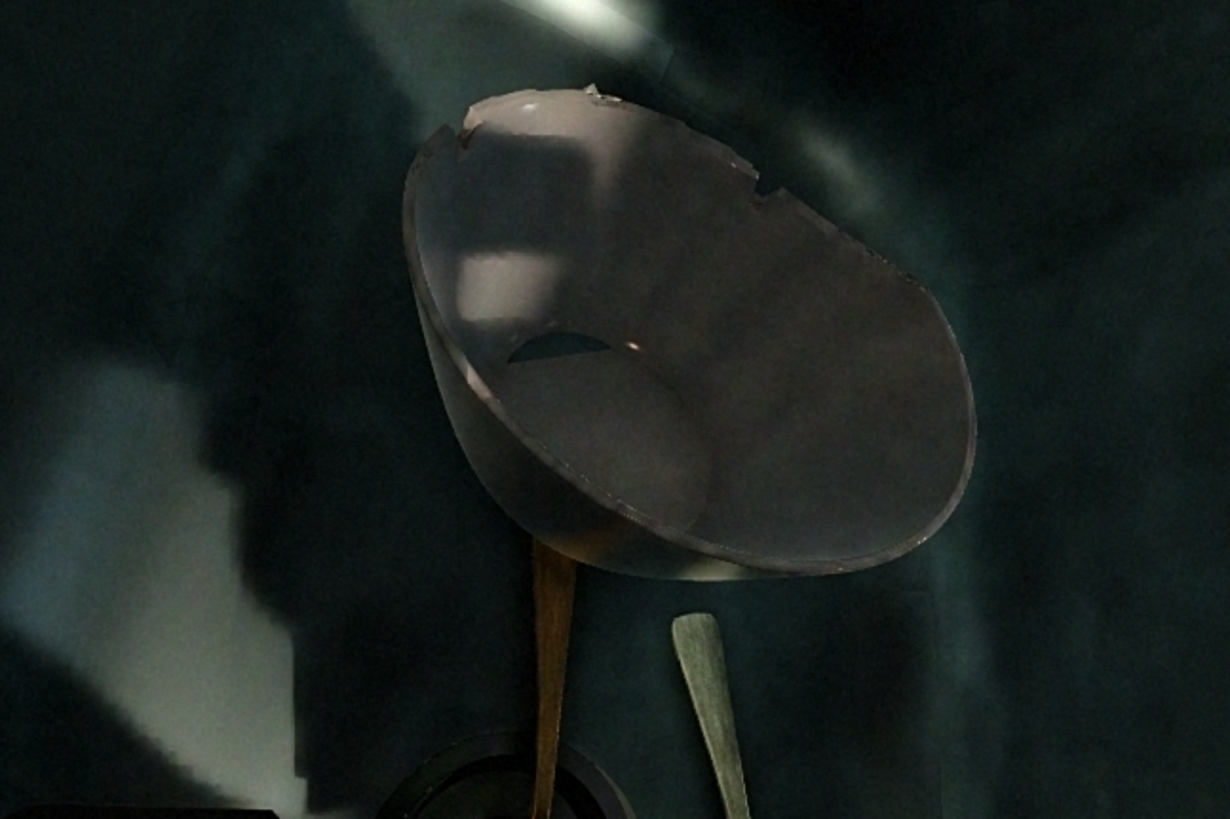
Tell me the width of the dish in the real world.
=> 143 millimetres
Can you tell how far the fork is from the camera?
=> 216 millimetres
What distance separates the dish from the camera?
=> 209 millimetres
